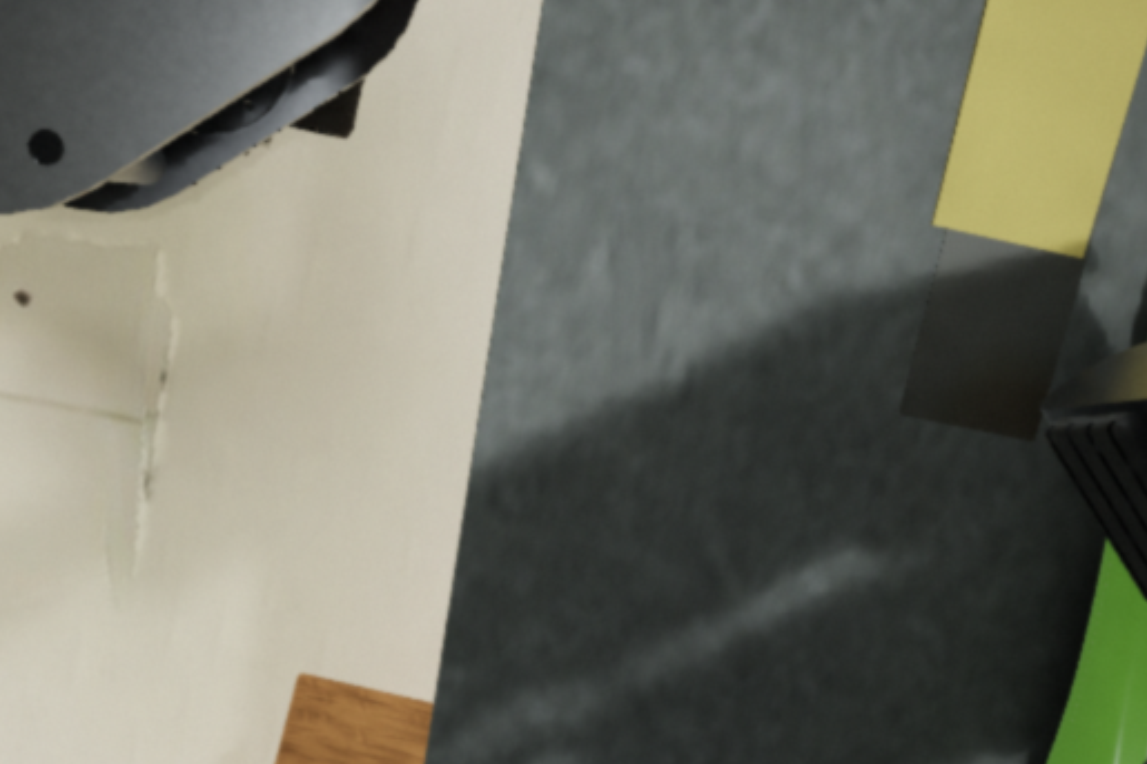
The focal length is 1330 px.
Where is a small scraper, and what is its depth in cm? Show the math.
Location: (1007, 301)
Edge pixels: (942, 177), (1099, 215)
Span in pixels = √((1099 - 942)² + (215 - 177)²) = 162 px
True span ≈ 1.9 cm
Distance from the camera = focal length × true span / span in pixels = 1330 × 1.9 / 162 = 15.6 cm
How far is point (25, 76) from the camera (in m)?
0.47
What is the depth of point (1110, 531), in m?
0.13
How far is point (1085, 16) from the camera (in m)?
0.14
